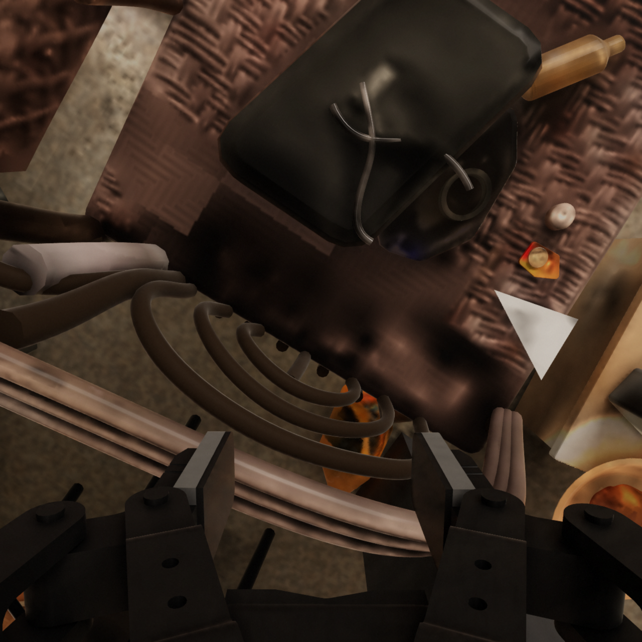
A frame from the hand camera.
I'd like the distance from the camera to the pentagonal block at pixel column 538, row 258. Estimated at 0.508m.
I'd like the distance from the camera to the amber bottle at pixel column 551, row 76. Estimated at 0.456m.
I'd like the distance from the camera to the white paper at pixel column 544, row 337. Estimated at 0.522m.
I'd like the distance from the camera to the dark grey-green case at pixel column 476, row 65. Estimated at 0.412m.
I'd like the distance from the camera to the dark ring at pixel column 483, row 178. Estimated at 0.467m.
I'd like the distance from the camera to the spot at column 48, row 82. Estimated at 0.364m.
